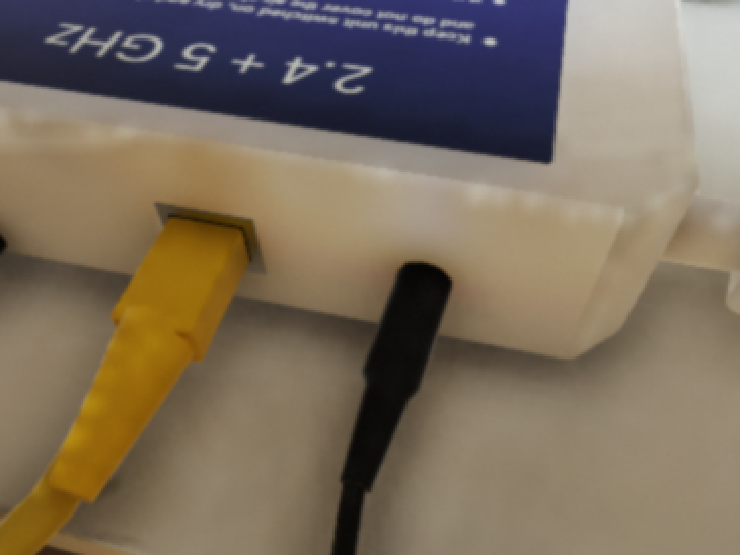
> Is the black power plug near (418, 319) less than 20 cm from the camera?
Yes
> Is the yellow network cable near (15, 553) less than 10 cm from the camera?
Yes
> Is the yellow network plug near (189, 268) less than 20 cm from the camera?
Yes
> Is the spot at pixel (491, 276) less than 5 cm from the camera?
No
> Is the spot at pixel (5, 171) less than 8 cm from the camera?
No
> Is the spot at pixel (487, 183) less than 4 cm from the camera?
No
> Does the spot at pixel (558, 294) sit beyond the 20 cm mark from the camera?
No
